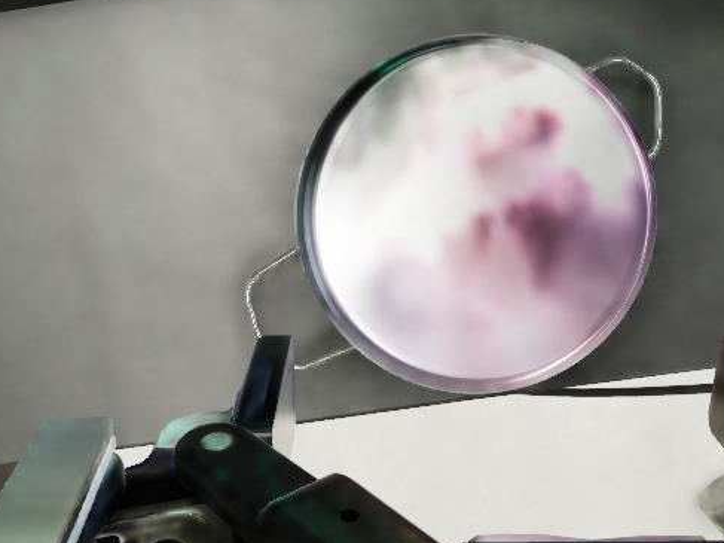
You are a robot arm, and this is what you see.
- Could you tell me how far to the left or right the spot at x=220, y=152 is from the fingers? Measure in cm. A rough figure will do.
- Should be 7 centimetres to the left.
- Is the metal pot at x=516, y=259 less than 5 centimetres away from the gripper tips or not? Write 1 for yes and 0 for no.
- 1
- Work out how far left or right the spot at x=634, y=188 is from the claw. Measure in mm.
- Approximately 34 millimetres to the right.
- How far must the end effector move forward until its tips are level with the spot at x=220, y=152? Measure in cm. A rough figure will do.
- Around 7 centimetres to go.
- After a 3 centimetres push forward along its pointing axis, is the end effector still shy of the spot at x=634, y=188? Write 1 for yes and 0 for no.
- 0
